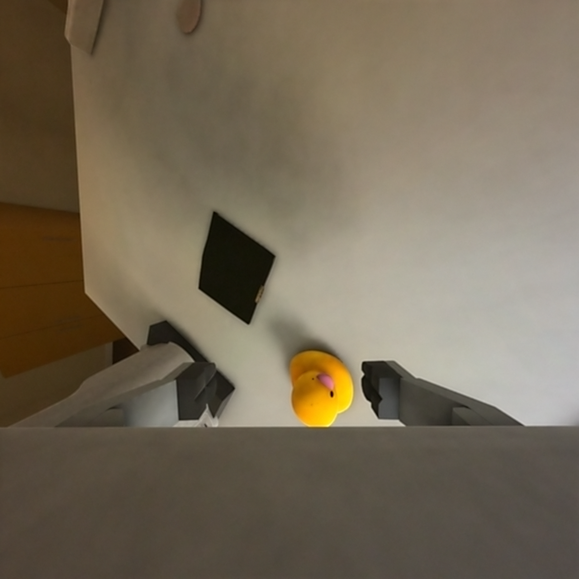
* **the surface at [348, 192] depth (from camera):** 5.7 inches
* **closest to lens, the surface at [310, 6] or the surface at [537, 264]:** the surface at [537, 264]
* **3D dist the yellow rubber duck at [322, 379] to the surface at [369, 343]:** 2.3 inches
* **the yellow rubber duck at [322, 379] z-depth:** 5.5 inches
